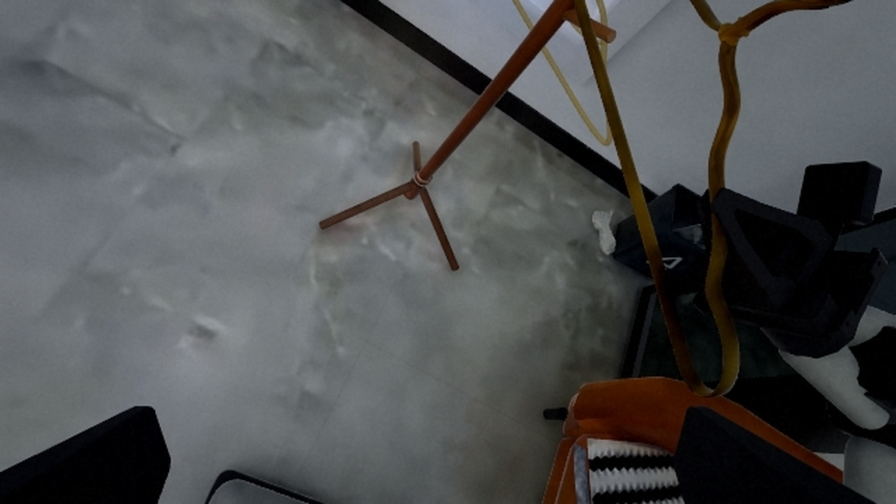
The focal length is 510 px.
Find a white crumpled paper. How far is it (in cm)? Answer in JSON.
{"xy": [605, 233], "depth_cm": 169.3}
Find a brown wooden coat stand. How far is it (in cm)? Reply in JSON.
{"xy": [520, 62], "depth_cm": 83.2}
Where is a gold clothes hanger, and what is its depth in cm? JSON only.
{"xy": [615, 118], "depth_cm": 39.1}
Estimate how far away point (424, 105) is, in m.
1.591
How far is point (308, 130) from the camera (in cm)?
141.0
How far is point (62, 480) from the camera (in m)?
0.065
